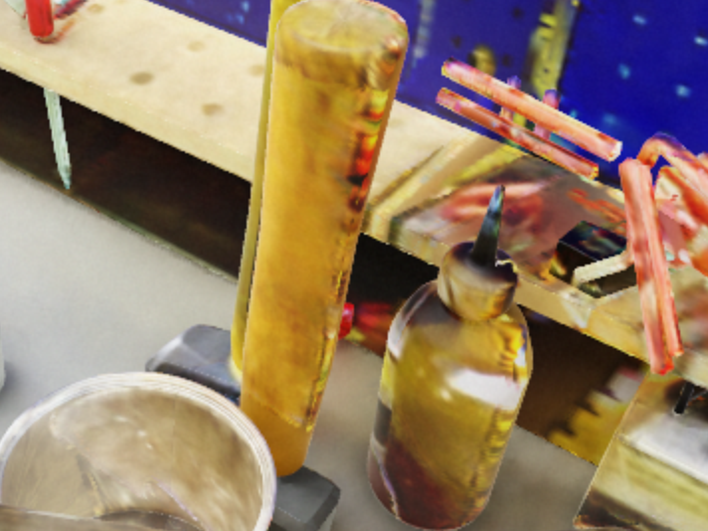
camera-to-squeeze bottle at (460, 444) distance ... 494 millimetres
farther from viewpoint the wooden handled hammer at (321, 122) vs point (84, 458) ... Point (84, 458)
depth to point (128, 168) ... 708 millimetres
farther from camera (point (661, 440) vs point (223, 18)) ... Point (223, 18)
distance from camera to point (253, 297) ... 452 millimetres
